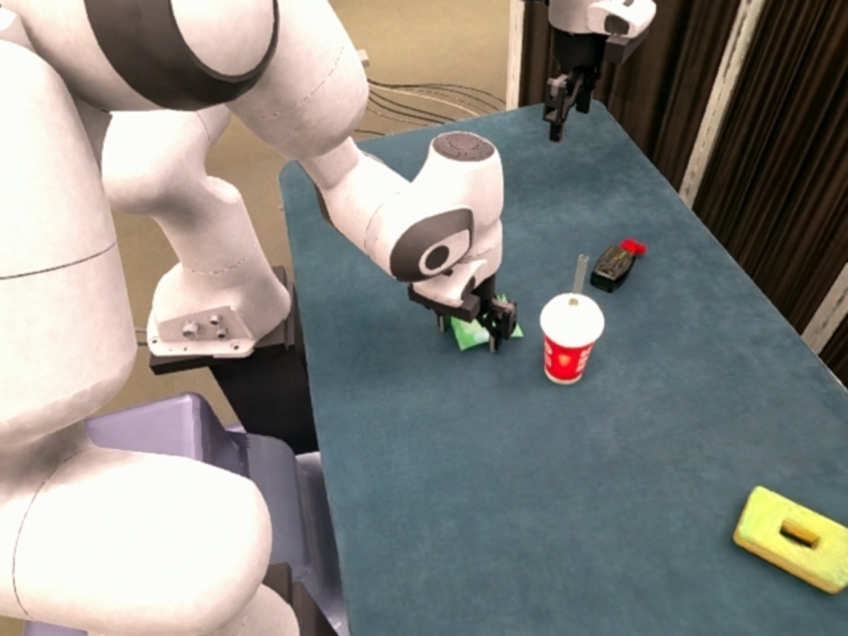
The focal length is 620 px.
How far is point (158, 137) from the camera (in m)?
0.66
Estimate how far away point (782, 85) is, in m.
1.28
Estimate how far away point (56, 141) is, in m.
0.30
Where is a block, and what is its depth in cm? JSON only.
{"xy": [831, 542], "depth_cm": 67.6}
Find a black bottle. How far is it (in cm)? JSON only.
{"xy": [603, 274], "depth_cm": 95.9}
